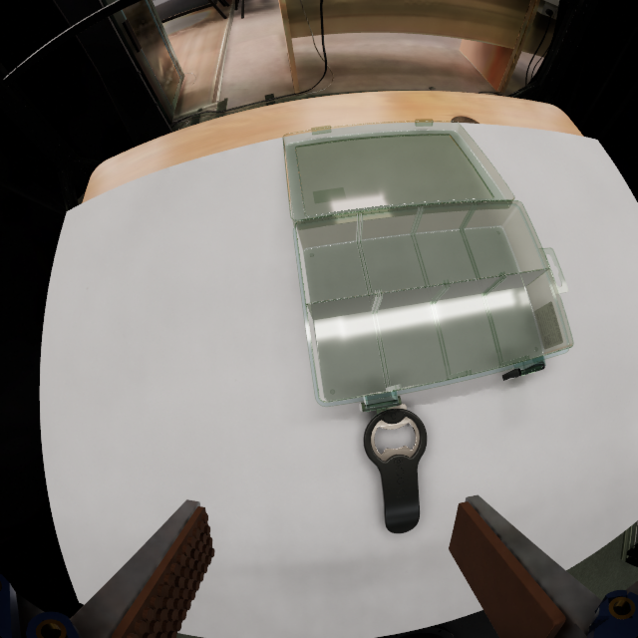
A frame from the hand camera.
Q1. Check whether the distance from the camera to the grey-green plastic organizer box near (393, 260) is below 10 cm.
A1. No

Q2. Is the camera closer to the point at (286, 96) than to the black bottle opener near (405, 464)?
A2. No

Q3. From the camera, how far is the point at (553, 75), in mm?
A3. 718 mm

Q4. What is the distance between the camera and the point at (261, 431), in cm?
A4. 21.8 cm

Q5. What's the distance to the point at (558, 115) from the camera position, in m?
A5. 0.331 m

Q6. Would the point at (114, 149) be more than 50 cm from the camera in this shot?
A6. Yes

